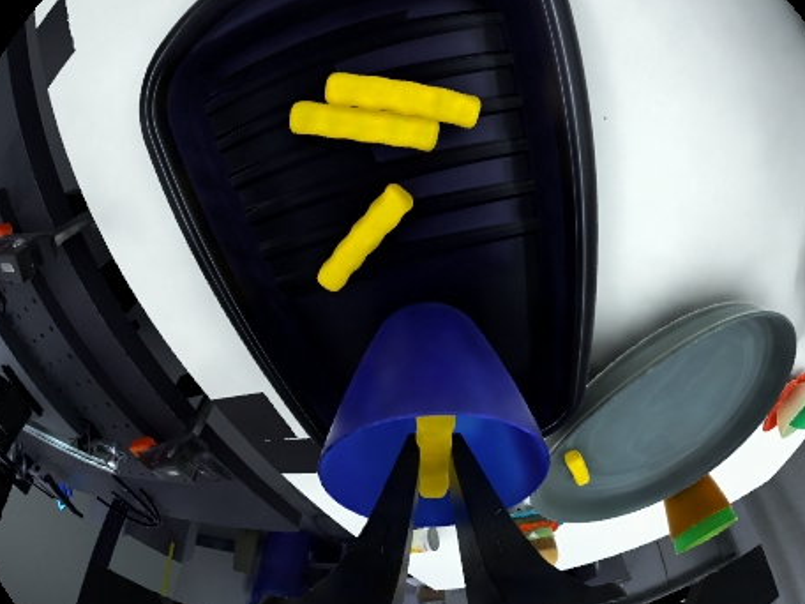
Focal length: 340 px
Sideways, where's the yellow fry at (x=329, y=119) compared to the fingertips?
3.5 centimeters left.
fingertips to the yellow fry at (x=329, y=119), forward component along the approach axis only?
4.7 centimeters.
